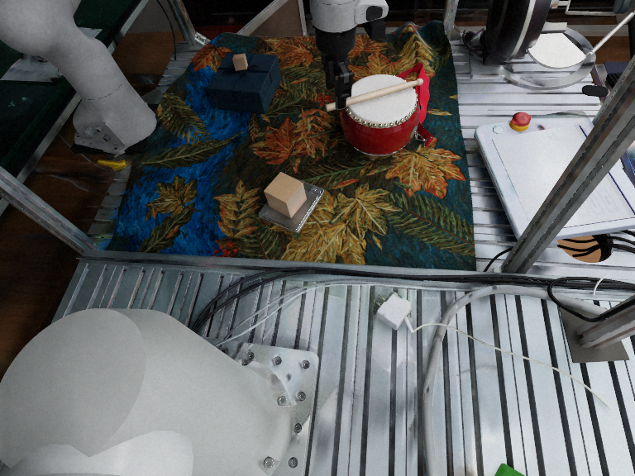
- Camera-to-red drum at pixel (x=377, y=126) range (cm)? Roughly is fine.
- 81 centimetres
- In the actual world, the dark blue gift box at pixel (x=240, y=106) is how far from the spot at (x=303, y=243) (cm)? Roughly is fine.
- 45 centimetres
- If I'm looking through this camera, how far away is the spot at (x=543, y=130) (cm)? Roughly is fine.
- 83 centimetres
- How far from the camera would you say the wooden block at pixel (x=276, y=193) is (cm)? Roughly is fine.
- 78 centimetres
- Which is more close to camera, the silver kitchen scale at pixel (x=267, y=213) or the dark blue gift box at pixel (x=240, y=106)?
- The silver kitchen scale
